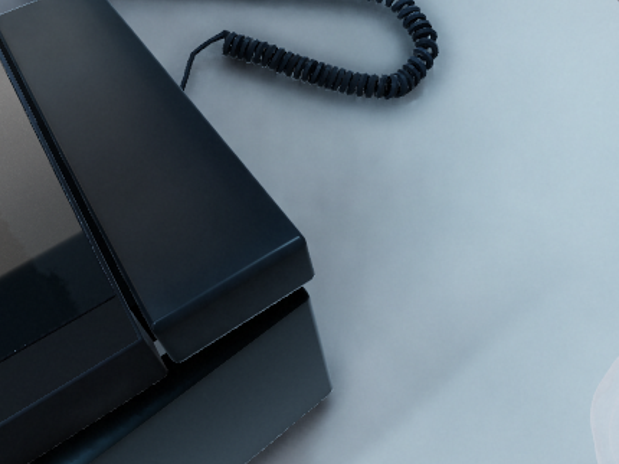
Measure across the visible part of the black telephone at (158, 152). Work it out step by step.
Real size ≈ 4.5 cm
Edge pixels: (80, 193), (211, 125)
Size in the image = √((211 - 80)² + (193 - 125)²) = 148 px
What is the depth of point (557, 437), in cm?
25.4
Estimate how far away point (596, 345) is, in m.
0.271
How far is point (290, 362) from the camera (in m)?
0.200
